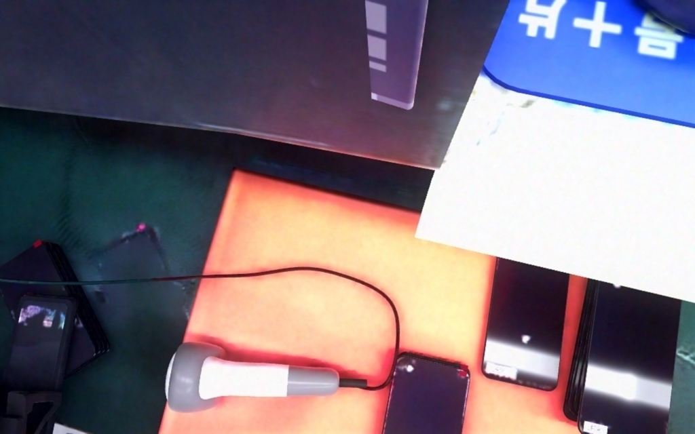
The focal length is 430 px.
Q1. From the camera's point of view, is the black cord @ (x=32, y=282) more than 80 cm away?
A1. no

Q2. Is the black phone @ (x=535, y=317) or is pixel (x=154, y=312) the farther one from the camera? Use a full sentence.
A2. Out of the black phone @ (x=535, y=317) and pixel (x=154, y=312), the one further from the camera is pixel (x=154, y=312).

Q3. Tell me how far into the scene pixel (x=436, y=314) sits, measured from the camera. Use a full sentence.
A3. The estimated depth of pixel (x=436, y=314) from the camera is 46.4 cm.

